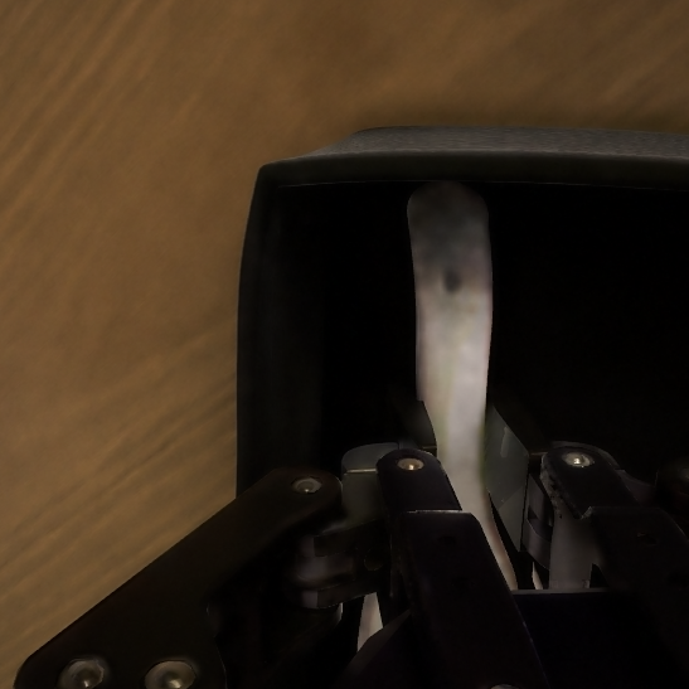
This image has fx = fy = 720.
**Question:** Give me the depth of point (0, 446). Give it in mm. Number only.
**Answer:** 242

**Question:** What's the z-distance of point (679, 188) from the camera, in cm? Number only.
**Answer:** 11.2

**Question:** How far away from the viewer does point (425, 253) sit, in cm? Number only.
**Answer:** 15.3

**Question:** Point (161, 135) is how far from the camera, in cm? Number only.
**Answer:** 19.5

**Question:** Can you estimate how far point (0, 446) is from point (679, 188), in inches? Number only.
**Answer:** 8.7

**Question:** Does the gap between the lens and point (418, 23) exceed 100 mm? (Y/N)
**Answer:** Y.

